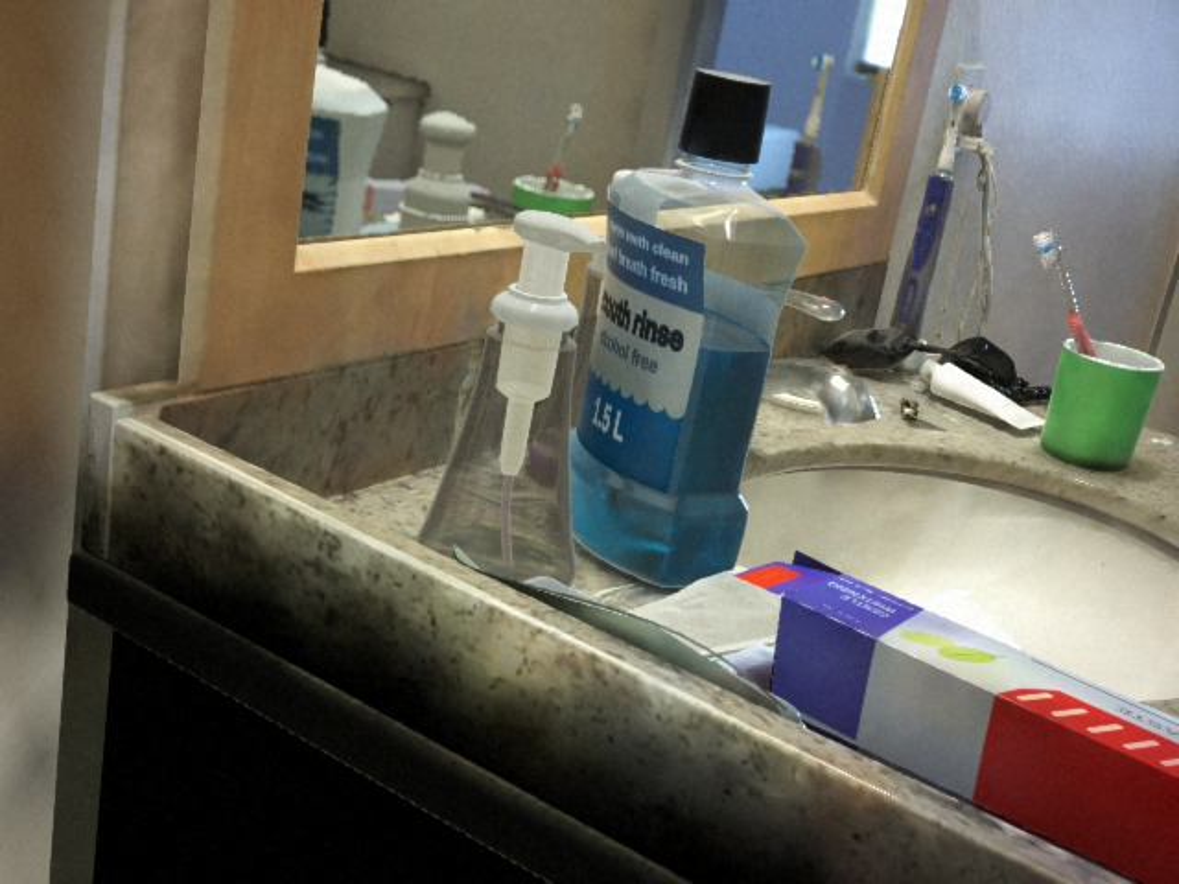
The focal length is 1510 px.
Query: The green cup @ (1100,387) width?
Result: About 0.070 metres.
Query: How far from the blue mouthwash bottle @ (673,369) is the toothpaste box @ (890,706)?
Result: About 0.264 metres.
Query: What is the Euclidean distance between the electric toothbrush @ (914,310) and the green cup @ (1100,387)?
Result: About 0.235 metres.
